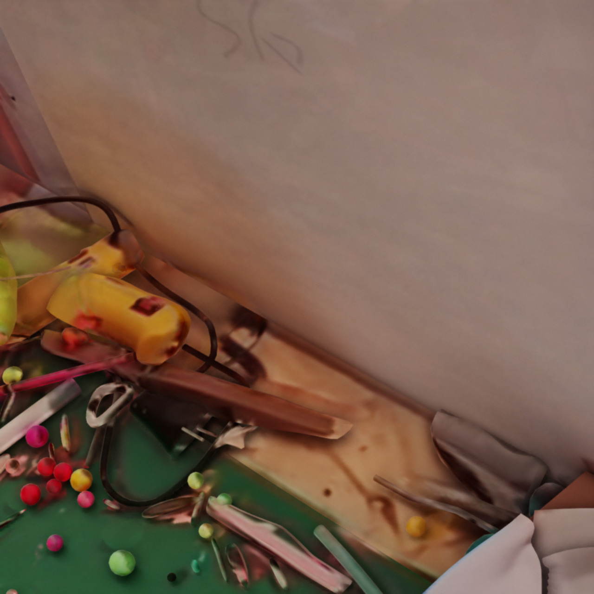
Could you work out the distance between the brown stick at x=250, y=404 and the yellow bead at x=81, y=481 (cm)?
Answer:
10
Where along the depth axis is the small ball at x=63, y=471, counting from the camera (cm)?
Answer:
92
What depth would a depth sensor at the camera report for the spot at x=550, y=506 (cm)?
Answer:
82
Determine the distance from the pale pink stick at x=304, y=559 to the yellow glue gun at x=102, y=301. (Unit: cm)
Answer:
21
